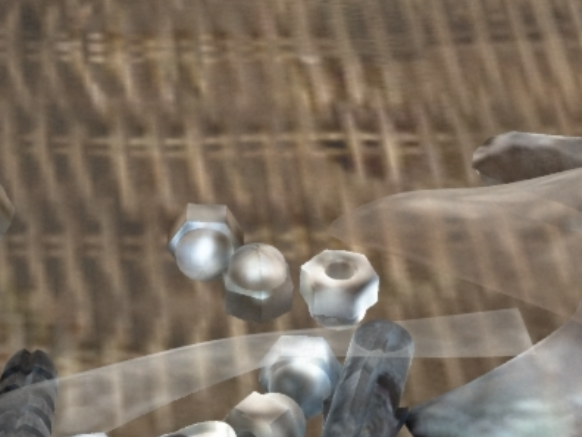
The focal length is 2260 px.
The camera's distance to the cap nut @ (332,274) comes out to 36.4 centimeters.
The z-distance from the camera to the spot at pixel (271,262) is 36.3 centimeters.
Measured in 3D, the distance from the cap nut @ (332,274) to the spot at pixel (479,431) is 4.1 centimeters.
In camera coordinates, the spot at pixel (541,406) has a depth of 34.3 centimeters.
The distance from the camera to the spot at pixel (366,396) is 33.7 centimeters.
